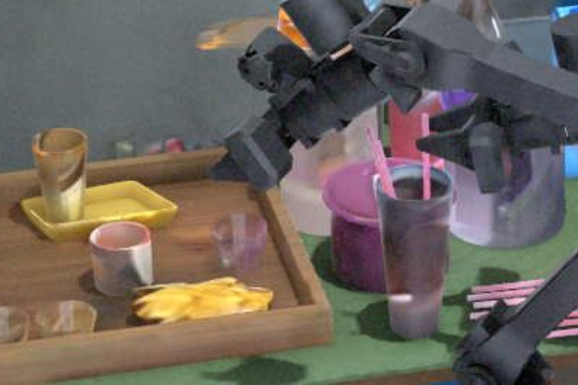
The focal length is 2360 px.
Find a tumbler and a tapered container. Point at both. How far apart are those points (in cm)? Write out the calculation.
Tumbler: at (409, 305), depth ≈ 247.7 cm
Tapered container: at (54, 156), depth ≈ 266.2 cm
Gap across the image ≈ 42.0 cm
Depth gap = 266.2 - 247.7 = 18.5 cm
Straight-line distance = sqrt(gap across the image^2 + depth gap^2) = sqrt(42.0^2 + 18.5^2) = 45.9 cm
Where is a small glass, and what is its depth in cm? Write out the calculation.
Position in the image: (237, 229)
Edges: (238, 212), (238, 275)
Span in pixels = 275 - 212 = 63 px
True span ≈ 7.3 cm
Depth = focal length * true span / span in pixels = 2360 * 7.3 / 63 = 273.5 cm
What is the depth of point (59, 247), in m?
2.681
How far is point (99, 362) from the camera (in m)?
2.450
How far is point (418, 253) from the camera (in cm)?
244.1
